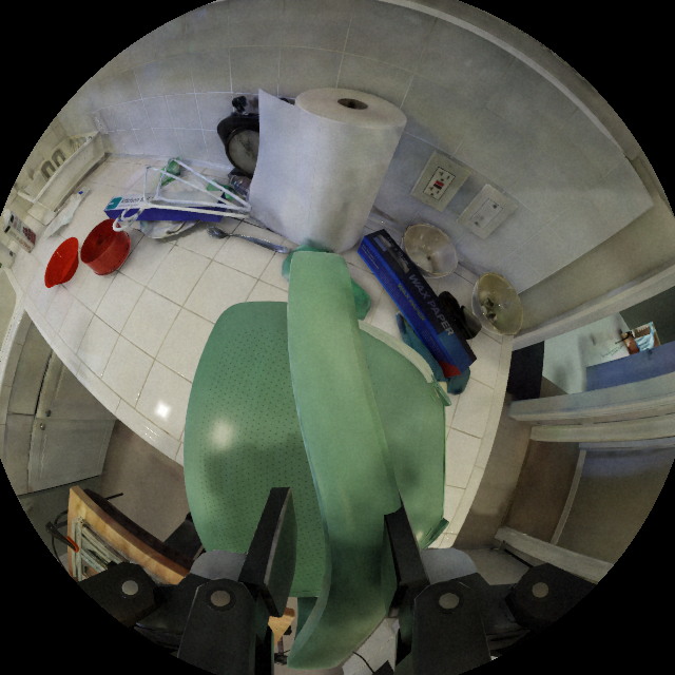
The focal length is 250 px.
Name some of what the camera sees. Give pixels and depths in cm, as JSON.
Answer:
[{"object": "bowl", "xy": [435, 259], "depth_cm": 50.0}, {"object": "white hangers", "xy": [148, 205], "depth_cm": 34.9}, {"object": "red container", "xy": [96, 250], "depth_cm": 36.7}, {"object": "cabinet door", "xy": [84, 454], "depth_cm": 68.8}, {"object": "wax paper box", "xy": [431, 310], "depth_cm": 41.1}]

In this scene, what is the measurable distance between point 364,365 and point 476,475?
512mm

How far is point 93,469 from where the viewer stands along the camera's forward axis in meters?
0.751

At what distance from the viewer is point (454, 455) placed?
407mm

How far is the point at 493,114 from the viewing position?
0.202m

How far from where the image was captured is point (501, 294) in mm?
489

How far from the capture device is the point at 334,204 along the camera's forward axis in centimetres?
33.8

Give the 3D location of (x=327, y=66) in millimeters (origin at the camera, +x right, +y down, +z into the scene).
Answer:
(-16, -427, 220)

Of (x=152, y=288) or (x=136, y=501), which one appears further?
(x=136, y=501)

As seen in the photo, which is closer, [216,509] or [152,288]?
[216,509]

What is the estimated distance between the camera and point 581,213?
24.3 centimetres

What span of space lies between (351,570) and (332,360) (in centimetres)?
6.2

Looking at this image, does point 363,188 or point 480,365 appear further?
point 480,365

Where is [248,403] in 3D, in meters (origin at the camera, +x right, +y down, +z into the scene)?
(-0.066, 0.049, 0.170)

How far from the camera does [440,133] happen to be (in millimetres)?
276

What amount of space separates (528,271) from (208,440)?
647 millimetres

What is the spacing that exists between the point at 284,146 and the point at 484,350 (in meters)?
0.546

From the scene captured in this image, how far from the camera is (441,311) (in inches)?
16.33
